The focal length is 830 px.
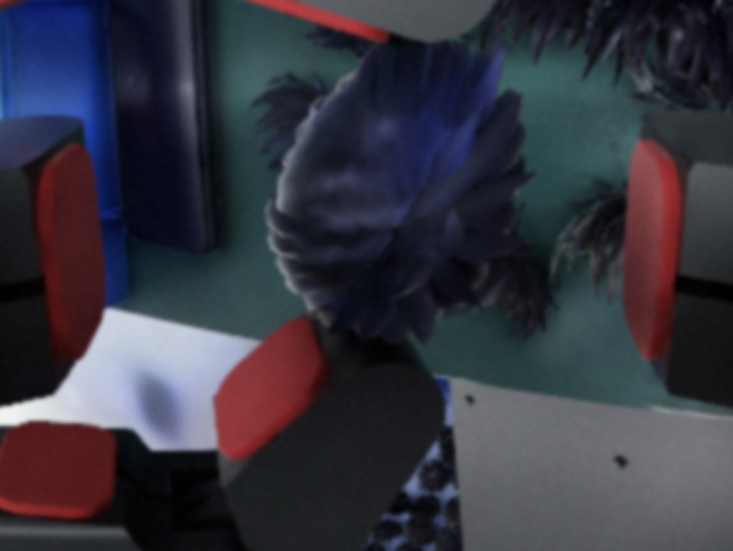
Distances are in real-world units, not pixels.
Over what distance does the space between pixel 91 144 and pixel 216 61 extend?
3.99 inches

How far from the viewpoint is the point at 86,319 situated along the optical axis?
0.138 m

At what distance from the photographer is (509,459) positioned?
73.0cm

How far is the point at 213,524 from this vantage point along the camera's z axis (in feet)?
0.583

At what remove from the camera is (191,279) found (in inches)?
18.70

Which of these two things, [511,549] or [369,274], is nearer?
[369,274]

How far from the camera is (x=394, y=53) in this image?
0.483ft

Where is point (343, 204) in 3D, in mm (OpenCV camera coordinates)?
(-4, -12, 144)

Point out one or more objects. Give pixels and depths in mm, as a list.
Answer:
- toy wig (343,254): 147 mm
- dark rectangular slab (161,26): 412 mm

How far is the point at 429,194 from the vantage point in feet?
0.462

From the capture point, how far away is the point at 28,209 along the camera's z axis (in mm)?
116

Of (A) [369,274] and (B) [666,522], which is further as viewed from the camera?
(B) [666,522]

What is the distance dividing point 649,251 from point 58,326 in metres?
0.095

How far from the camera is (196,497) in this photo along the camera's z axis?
0.607 ft

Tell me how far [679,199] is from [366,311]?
6.0 cm

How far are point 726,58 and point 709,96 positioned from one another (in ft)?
0.073

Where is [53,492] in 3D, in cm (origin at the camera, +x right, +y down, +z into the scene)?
(-6.5, 4.7, 16.2)
